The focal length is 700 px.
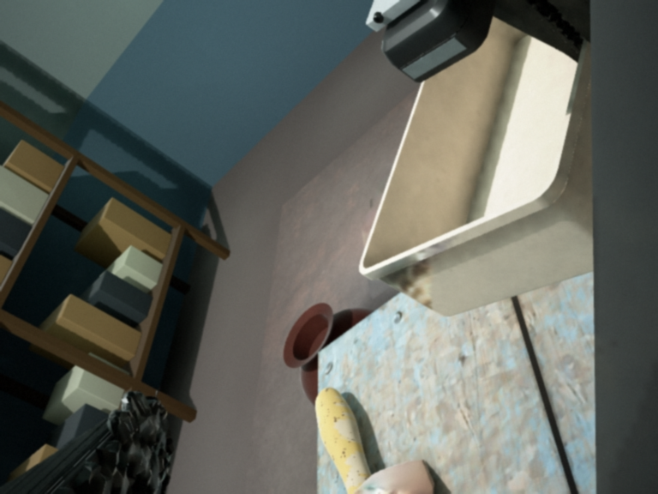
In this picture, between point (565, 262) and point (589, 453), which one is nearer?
point (565, 262)

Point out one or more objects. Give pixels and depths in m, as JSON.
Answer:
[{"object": "paint brush", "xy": [331, 401], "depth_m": 0.571}]

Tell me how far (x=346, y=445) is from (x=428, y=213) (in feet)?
0.697

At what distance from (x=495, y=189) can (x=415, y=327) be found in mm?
201

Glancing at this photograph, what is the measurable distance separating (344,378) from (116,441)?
1.758 ft

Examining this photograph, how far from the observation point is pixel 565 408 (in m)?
0.423

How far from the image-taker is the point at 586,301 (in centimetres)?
45.6

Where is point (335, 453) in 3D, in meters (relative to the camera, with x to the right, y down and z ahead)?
(0.005, 0.155, 0.529)

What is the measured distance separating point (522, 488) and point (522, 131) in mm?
211

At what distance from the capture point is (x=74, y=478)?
8.1 centimetres

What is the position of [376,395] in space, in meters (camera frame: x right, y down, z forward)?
(0.039, 0.121, 0.571)

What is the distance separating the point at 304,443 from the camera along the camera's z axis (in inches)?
72.55

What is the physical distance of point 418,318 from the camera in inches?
23.01

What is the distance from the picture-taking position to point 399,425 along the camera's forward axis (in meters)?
0.530

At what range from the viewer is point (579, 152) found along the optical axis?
293mm

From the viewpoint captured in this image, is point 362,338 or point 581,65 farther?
point 362,338

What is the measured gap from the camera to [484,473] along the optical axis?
443mm

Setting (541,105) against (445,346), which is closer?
(541,105)
